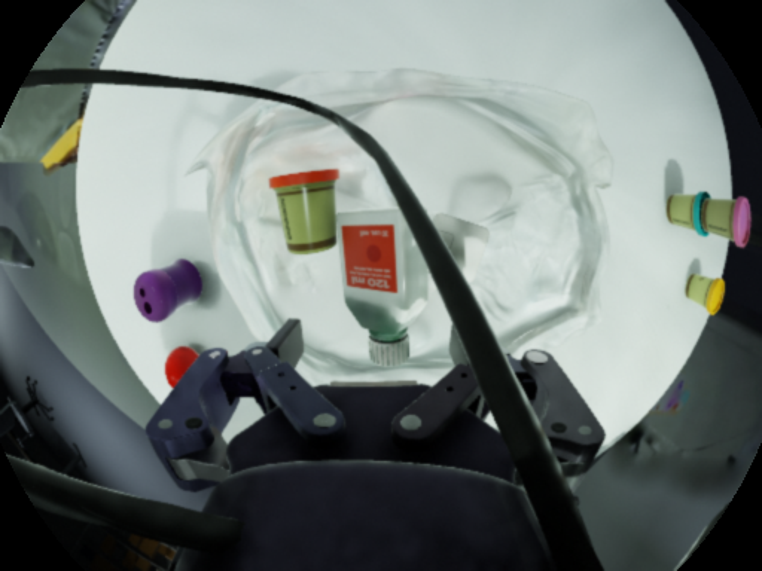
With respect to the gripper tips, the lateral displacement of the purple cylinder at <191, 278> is 17 cm to the left.
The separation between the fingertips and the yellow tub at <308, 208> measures 9 cm.
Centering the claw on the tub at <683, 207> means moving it 34 cm to the right and 11 cm up.
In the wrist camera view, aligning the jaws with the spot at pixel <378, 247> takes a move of 0 cm to the right and 5 cm up.
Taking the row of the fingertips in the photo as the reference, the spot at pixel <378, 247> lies above it.
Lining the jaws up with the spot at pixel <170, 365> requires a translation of 20 cm to the left and 6 cm down.
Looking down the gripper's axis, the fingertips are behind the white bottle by 1 cm.
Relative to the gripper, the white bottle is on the right.
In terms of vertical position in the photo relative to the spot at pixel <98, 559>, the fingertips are further up.
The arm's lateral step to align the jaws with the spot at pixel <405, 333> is 2 cm to the right.
